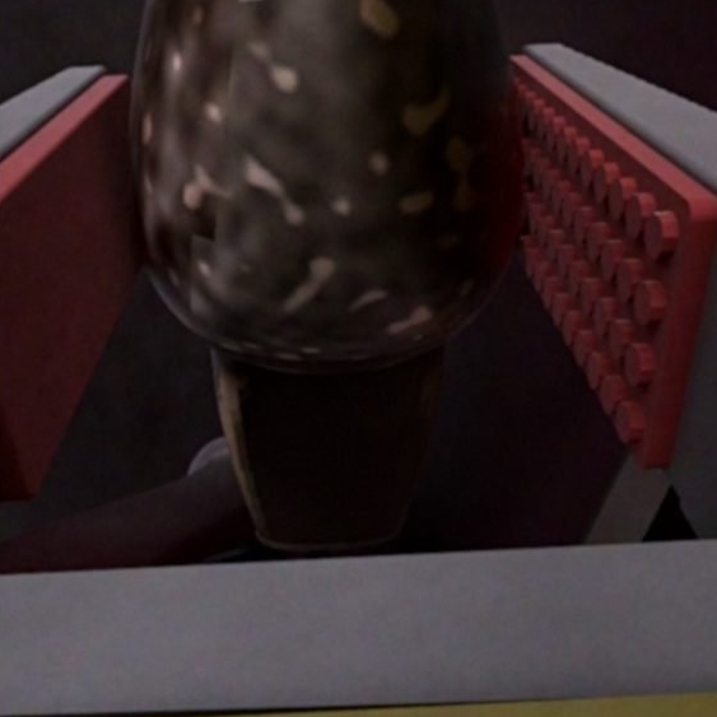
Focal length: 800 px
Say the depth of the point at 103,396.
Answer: 35.7 cm.
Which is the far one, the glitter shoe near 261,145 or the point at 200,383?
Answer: The point at 200,383.
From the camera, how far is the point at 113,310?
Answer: 8.6 cm.
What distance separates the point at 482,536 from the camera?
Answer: 16.5 cm.
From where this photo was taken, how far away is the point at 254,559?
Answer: 20.4 cm.
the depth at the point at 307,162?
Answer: 6.9 cm.
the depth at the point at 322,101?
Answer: 6.6 cm.
